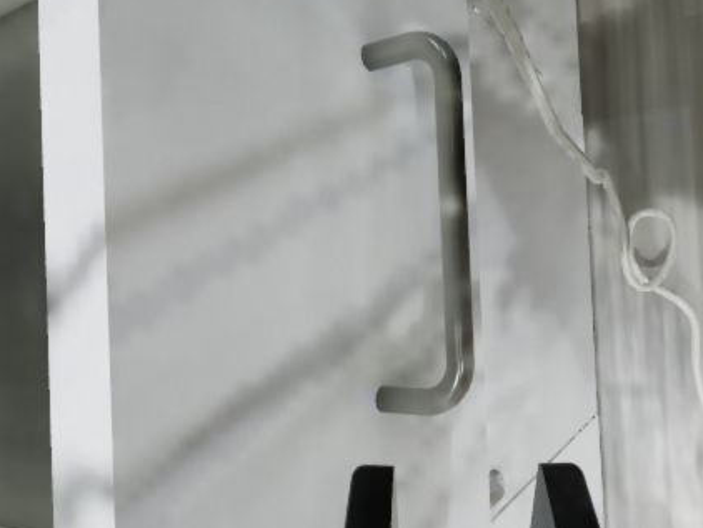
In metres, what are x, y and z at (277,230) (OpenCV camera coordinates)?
(-0.017, -0.008, 0.136)

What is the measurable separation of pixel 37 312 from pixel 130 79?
0.931 feet

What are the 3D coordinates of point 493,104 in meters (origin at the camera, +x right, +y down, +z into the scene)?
(0.120, -0.133, 0.464)

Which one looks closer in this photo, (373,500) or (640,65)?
(373,500)

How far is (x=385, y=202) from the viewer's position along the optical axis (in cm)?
17.4

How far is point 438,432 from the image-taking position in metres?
0.193

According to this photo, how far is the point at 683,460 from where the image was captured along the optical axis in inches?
27.86

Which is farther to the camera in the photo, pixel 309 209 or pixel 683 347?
pixel 683 347

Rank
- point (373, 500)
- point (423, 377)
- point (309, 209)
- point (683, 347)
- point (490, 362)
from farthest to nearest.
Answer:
point (683, 347) → point (490, 362) → point (423, 377) → point (309, 209) → point (373, 500)

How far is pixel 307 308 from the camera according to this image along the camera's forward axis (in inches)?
5.60

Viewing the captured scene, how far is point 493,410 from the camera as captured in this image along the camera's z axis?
43.0cm

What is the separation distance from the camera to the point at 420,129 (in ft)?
0.638

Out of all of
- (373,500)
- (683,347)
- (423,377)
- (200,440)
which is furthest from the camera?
(683,347)

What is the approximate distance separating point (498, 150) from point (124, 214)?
407mm

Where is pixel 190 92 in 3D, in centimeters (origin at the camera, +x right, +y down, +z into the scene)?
(-3.1, -3.4, 11.8)

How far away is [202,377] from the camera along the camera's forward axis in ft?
0.382

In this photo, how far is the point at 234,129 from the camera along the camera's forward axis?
0.416ft

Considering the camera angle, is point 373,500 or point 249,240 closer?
point 373,500

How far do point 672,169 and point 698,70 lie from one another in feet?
0.432

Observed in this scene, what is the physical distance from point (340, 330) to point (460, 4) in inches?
5.97

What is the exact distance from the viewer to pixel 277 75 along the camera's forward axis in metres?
0.139

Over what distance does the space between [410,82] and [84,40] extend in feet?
0.360

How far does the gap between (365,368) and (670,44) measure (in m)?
0.780
